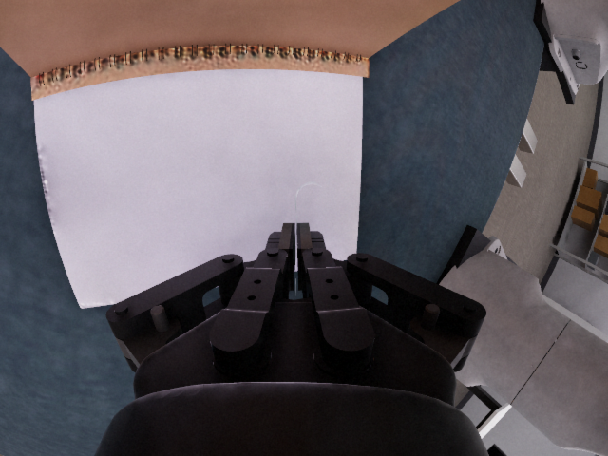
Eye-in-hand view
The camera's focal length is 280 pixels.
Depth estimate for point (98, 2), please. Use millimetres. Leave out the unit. 62
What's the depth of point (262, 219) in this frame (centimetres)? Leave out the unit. 17.4
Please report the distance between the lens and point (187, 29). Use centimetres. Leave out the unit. 10.4
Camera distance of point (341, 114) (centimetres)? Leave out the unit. 16.8
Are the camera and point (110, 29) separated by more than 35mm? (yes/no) Yes
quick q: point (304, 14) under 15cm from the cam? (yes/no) Yes
